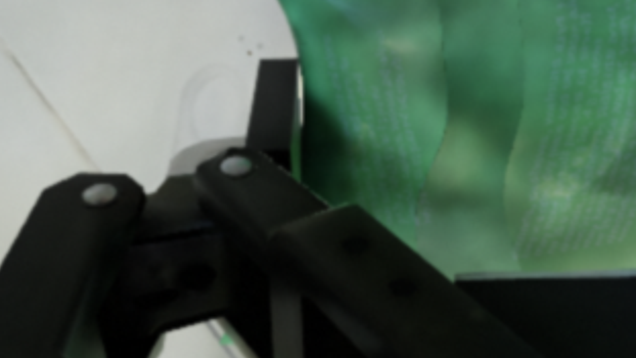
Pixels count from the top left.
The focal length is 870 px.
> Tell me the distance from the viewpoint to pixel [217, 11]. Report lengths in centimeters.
About 30.4 cm.
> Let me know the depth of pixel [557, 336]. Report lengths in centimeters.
That's 9.4 cm.
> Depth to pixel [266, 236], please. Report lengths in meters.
About 0.107 m from the camera.
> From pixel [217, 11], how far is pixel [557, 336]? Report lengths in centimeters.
I get 23.1 cm.
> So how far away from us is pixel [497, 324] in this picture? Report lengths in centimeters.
8.6 cm.
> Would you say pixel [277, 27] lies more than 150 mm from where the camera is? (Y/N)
Y
